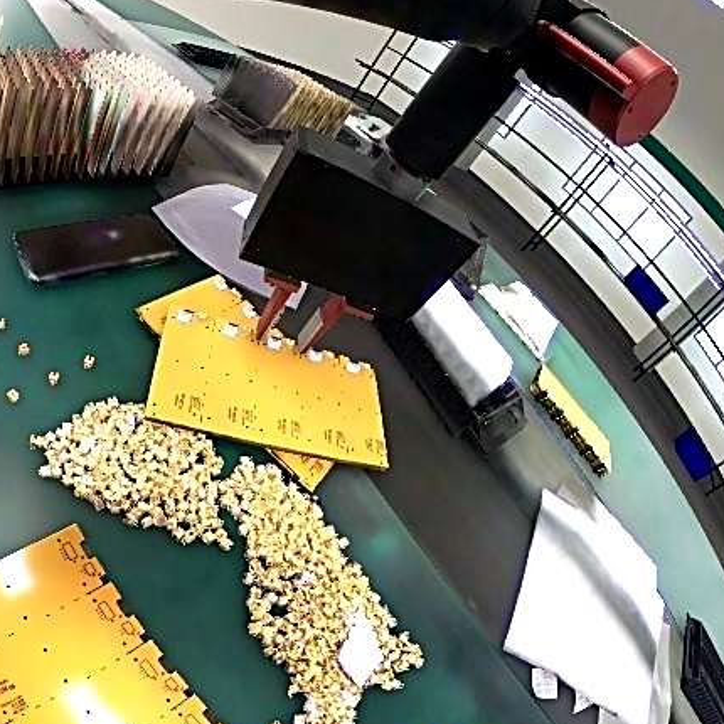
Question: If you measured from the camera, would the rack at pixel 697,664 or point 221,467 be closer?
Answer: point 221,467

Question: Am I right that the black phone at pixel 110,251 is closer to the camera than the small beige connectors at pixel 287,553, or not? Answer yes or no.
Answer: no

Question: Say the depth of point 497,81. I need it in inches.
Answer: 7.4 inches

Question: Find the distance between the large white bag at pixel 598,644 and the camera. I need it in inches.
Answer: 15.0 inches

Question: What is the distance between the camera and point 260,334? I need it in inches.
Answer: 13.5 inches

